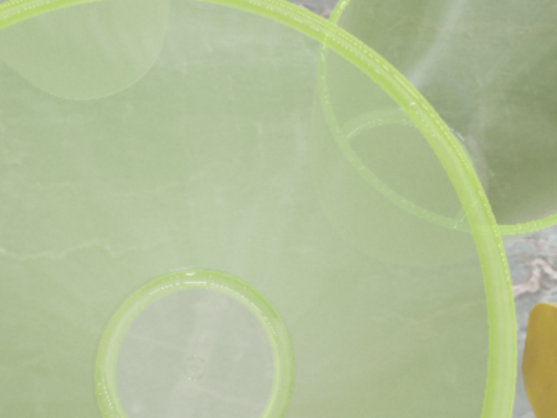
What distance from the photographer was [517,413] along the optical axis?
211mm

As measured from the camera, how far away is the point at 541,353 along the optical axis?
0.099 m

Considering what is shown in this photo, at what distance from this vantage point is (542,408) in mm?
99

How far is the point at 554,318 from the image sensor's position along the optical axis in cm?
9.4

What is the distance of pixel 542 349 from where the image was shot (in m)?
0.098
